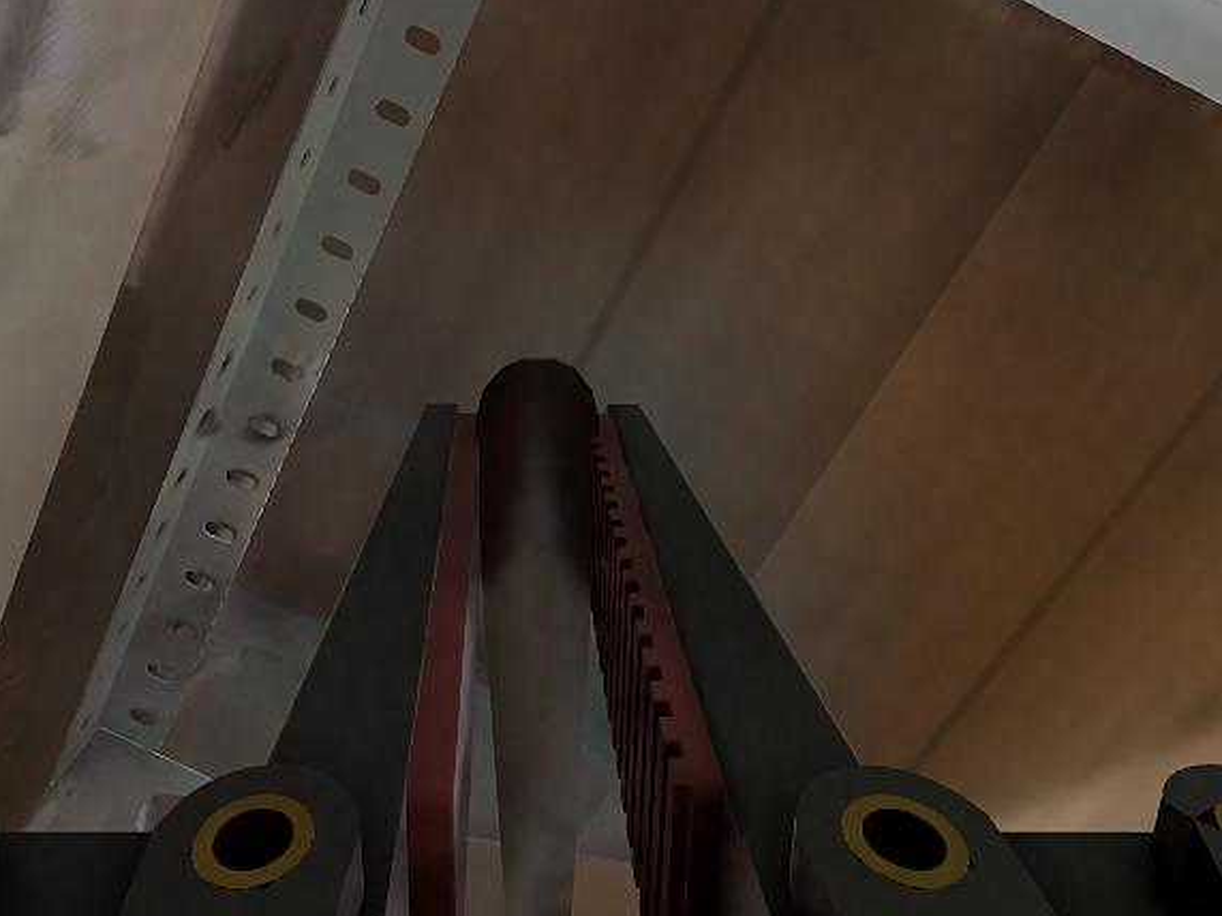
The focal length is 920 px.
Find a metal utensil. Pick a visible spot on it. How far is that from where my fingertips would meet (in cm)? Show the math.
Where the fingertips would meet: pixel (532, 491), depth ≈ 12.5 cm
Metal utensil: pixel (542, 758), depth ≈ 12.2 cm
Ahead = object depth − fingertip depth = 12.2 − 12.5 = -0.3 cm
Right of the fingertips ≈ 0.1 cm
Down from the fingertips ≈ 3.5 cm
Straight-line distance = √(ahead² + right² + down²) = √((-0.3)² + 0.1² + 3.5²) = 3.5 cm
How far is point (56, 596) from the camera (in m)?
0.393
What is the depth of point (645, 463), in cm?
10.5
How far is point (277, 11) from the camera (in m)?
0.315
